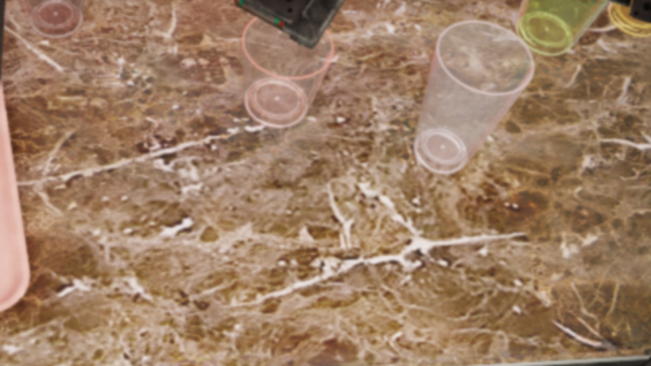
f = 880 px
the clear glass at pixel 493,62 depth (from camera): 80.0cm.
spatial distance the surface at 642,304 to the clear glass at pixel 493,62: 25.1cm.
far object the surface at 205,341 vs the surface at 537,218: The surface at 537,218.
the surface at 467,237 distance from lens: 81.7cm.
